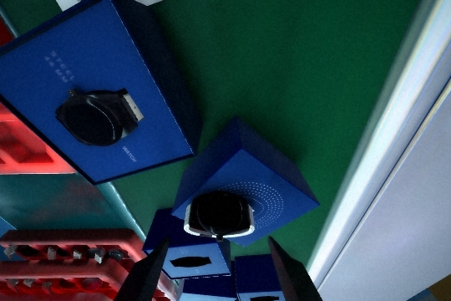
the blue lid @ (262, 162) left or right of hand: right
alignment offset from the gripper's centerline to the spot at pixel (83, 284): left 27.9 centimetres, down 23.5 centimetres
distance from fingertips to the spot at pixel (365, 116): 22.9 centimetres
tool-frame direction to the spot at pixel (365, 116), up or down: up
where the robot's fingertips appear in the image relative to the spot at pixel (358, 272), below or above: above
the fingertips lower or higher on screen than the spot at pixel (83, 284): higher
